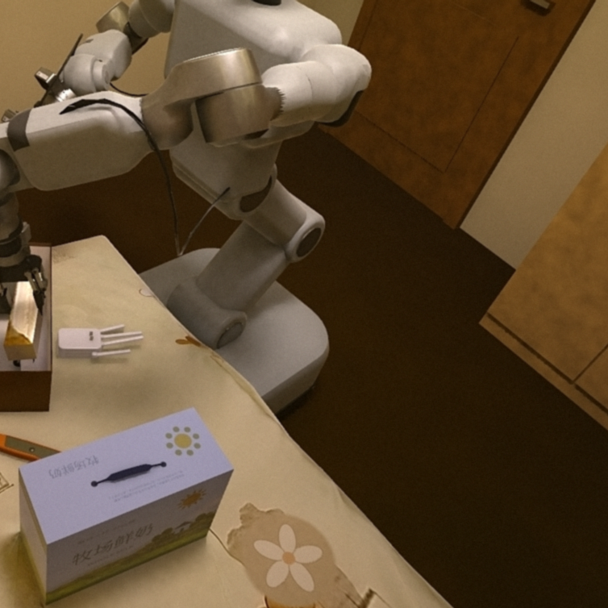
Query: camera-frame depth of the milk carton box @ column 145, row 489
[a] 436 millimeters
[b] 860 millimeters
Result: [b] 860 millimeters
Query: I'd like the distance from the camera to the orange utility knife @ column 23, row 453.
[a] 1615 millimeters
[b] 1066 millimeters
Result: [b] 1066 millimeters
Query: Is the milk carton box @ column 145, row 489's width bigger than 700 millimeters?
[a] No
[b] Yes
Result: [a] No
